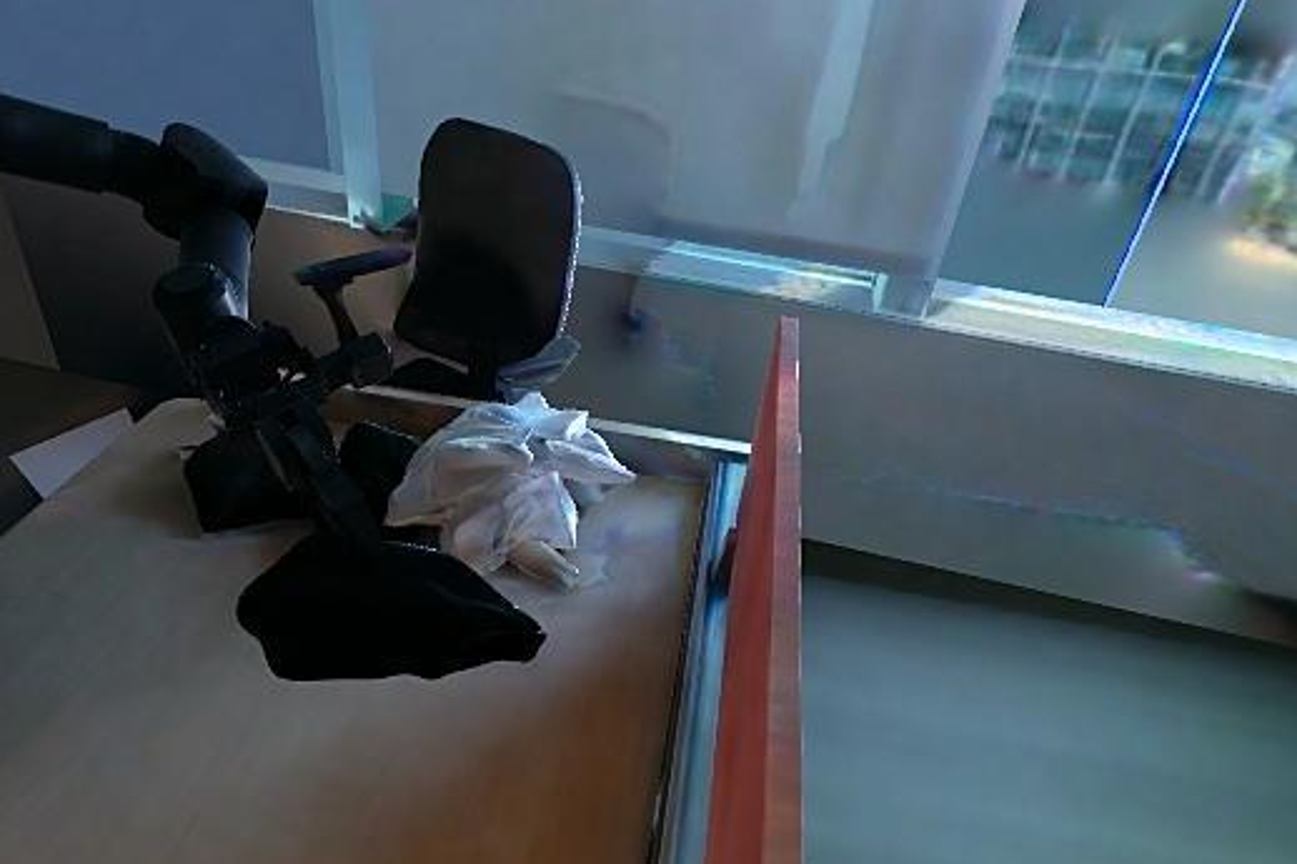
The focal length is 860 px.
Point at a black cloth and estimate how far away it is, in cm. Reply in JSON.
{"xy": [299, 617], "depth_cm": 73.5}
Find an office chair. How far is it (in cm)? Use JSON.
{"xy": [474, 271], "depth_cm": 187.1}
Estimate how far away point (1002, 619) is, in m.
2.297
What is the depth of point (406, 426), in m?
1.443
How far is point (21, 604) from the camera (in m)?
1.064
